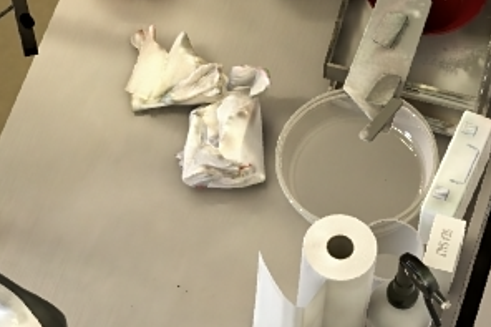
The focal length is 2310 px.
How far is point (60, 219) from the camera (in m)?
3.73
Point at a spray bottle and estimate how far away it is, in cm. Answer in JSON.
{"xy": [397, 316], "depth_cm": 350.8}
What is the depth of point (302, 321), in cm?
340.9
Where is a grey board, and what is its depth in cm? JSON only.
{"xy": [392, 39], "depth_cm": 379.7}
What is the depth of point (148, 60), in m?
3.85
